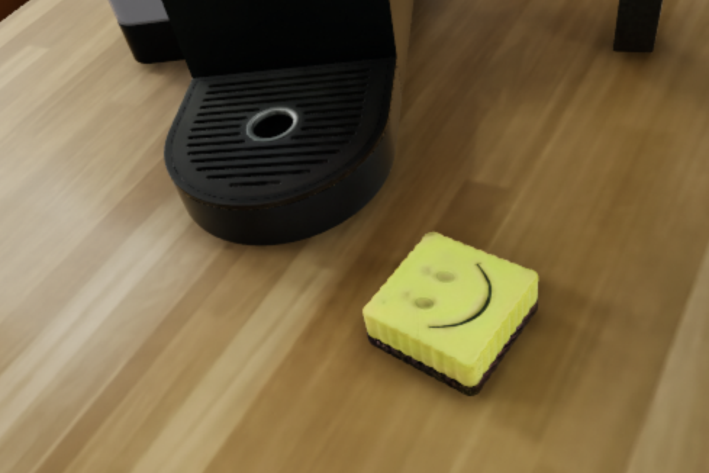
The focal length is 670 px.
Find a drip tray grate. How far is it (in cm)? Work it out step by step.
Location: (202, 155)
Edge pixels: (171, 146), (376, 125)
Size in pixels = √((376 − 171)² + (146 − 125)²) = 206 px
True size ≈ 10.8 cm
Depth = focal length × true size ÷ size in pixels = 670 × 10.8 ÷ 206 = 35.1 cm
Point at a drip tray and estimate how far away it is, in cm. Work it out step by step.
Location: (263, 229)
Edge pixels: (166, 168), (395, 144)
Size in pixels = √((395 − 166)² + (168 − 144)²) = 230 px
True size ≈ 11.6 cm
Depth = focal length × true size ÷ size in pixels = 670 × 11.6 ÷ 230 = 33.8 cm
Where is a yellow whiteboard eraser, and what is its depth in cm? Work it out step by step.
Location: (454, 338)
Edge pixels: (393, 275), (514, 341)
Size in pixels = √((514 − 393)² + (341 − 275)²) = 138 px
True size ≈ 5.4 cm
Depth = focal length × true size ÷ size in pixels = 670 × 5.4 ÷ 138 = 26.2 cm
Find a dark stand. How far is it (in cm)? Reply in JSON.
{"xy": [637, 9], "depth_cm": 34.5}
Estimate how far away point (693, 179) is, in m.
0.299
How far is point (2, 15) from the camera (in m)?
1.834
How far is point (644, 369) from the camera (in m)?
0.247
